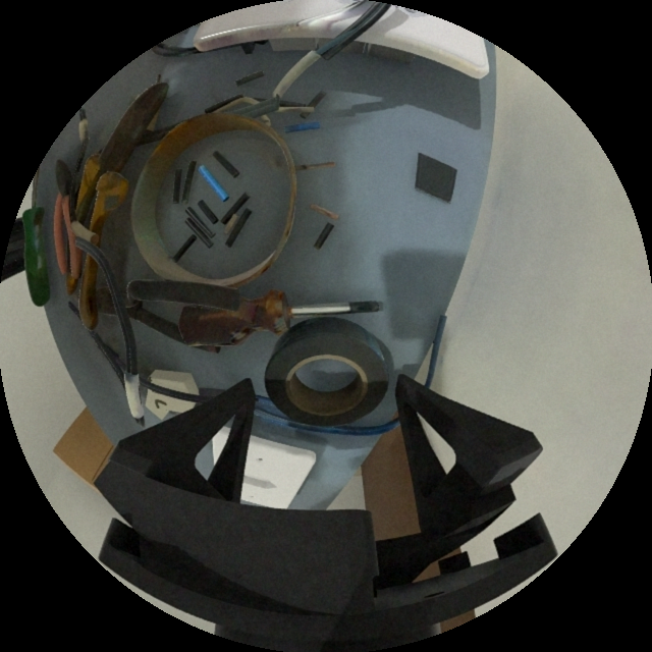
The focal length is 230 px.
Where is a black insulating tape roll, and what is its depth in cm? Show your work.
Pixel: (281, 381)
Opposite edges: (264, 371), (388, 371)
Size in the image = 388 − 264 = 124 px
Real size ≈ 6.1 cm
Distance from the camera = focal length × real size ÷ size in the image = 230 × 6.1 ÷ 124 = 11.3 cm
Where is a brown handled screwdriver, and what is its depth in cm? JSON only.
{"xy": [224, 332], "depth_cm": 9.1}
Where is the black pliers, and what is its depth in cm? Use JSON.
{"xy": [182, 293], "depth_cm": 8.2}
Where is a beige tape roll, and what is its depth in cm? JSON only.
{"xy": [207, 122], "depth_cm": 5.9}
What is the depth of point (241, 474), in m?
0.09
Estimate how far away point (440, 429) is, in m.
0.07
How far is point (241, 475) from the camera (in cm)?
8.5
